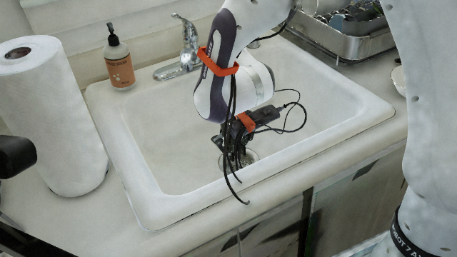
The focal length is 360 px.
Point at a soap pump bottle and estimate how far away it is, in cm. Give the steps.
Position in the image: (116, 67)
Opposite edges: (108, 22), (126, 89)
Size in the image = sqrt((126 - 108)^2 + (89 - 22)^2) = 69 px
Real size ≈ 18.0 cm
Depth = focal length * real size / size in the image = 360 * 18.0 / 69 = 93.9 cm
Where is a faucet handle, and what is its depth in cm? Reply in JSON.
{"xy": [193, 36], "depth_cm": 97.4}
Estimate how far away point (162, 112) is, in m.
1.032
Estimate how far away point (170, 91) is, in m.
1.008
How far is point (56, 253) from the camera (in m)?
0.310
